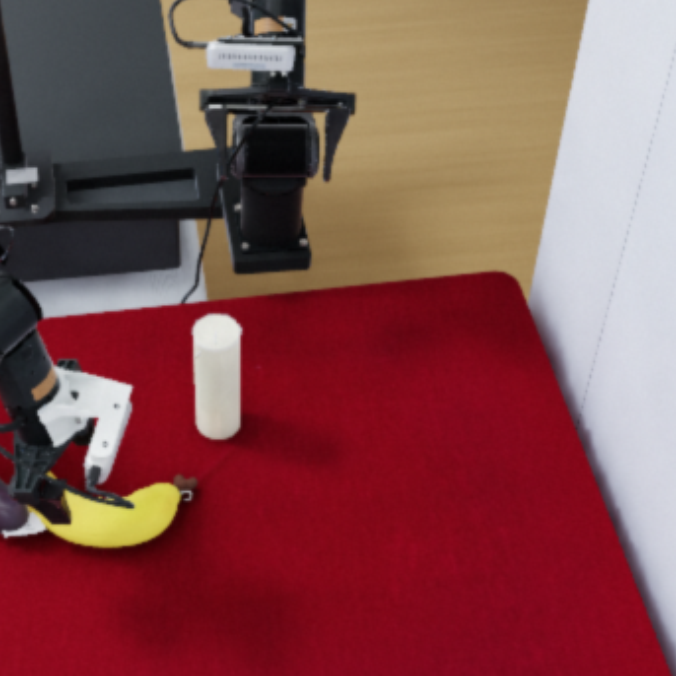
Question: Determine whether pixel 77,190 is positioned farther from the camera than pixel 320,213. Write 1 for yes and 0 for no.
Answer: 0

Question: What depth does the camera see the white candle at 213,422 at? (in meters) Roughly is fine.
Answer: about 1.6 m

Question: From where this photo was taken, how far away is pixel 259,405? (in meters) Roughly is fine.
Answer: about 1.6 m

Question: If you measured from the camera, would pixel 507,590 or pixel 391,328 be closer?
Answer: pixel 507,590

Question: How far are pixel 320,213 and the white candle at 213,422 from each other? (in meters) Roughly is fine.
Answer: about 1.4 m

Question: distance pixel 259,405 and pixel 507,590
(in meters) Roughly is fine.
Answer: about 0.3 m

